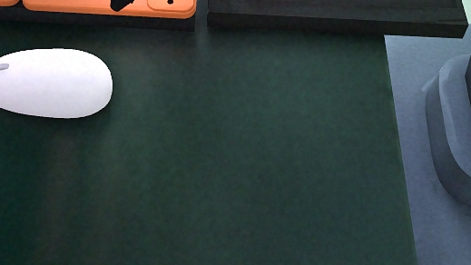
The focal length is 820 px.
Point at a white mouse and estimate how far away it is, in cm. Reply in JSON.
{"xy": [79, 90], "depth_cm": 69.3}
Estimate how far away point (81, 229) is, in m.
0.653
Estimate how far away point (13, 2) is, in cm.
76.7
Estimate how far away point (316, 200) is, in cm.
67.2
